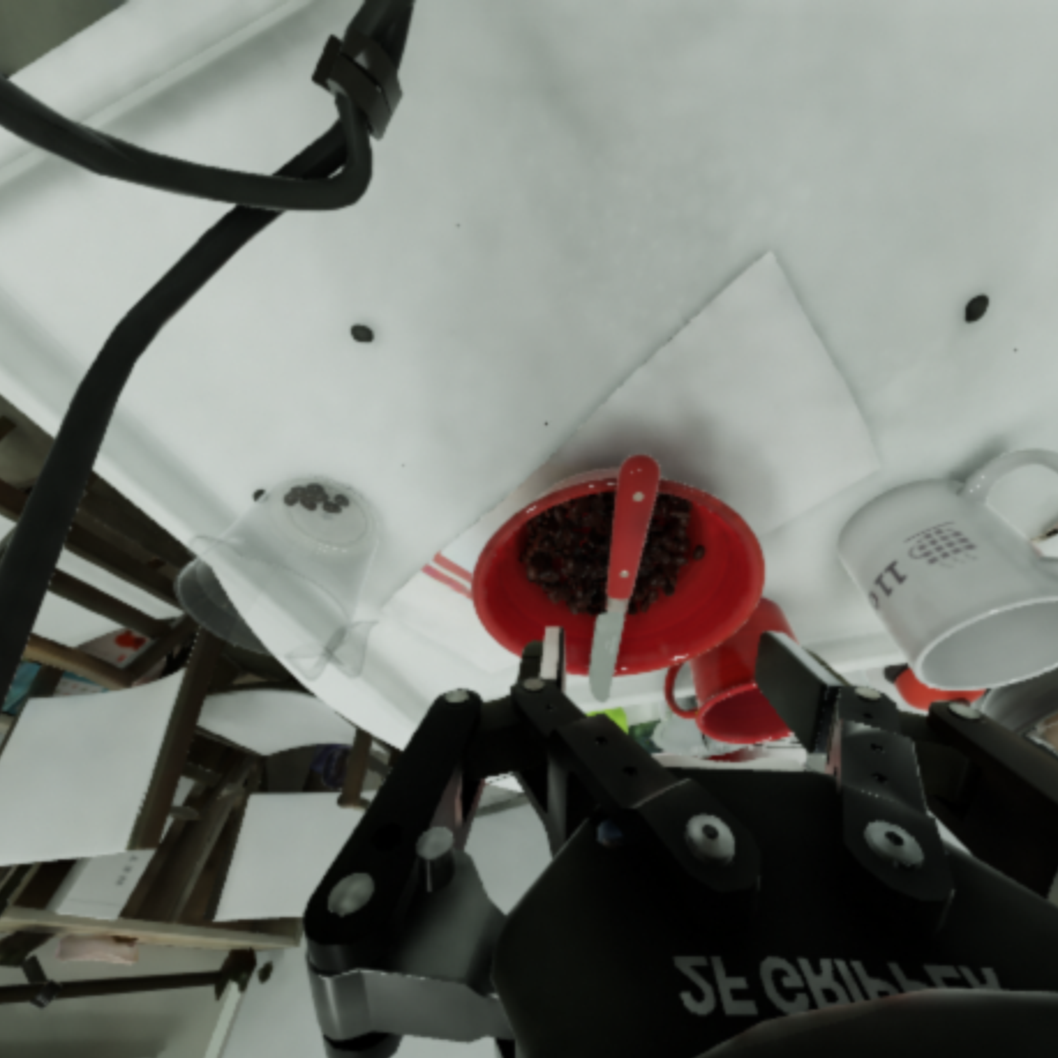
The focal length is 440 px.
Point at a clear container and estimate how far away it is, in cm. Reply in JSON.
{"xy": [310, 590], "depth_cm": 28.6}
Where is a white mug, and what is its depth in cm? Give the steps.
Pixel: (999, 615)
Opposite edges: (964, 483), (1024, 678)
Size in the image = √((1024 - 964)² + (678 - 483)²) = 204 px
Physical size ≈ 11.1 cm
Distance from the camera = focal length × physical size / size in the image = 440 × 11.1 / 204 = 23.9 cm
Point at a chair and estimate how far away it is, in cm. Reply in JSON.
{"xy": [125, 784], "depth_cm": 82.0}
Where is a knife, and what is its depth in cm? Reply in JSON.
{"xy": [622, 583], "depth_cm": 23.0}
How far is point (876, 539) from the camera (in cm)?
26.3
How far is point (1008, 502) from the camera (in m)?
0.278
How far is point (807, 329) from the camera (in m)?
0.206
